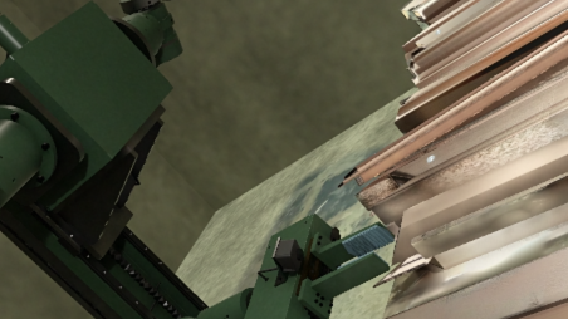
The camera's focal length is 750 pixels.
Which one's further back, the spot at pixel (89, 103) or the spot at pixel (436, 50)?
spot at pixel (89, 103)

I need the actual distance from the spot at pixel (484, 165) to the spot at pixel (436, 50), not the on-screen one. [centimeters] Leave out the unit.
34.2

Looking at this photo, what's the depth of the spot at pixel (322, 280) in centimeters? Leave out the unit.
70.5

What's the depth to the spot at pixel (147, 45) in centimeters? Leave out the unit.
132.1

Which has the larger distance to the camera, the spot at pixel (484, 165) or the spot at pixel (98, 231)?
spot at pixel (98, 231)

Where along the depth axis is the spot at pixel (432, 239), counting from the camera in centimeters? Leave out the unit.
63.2

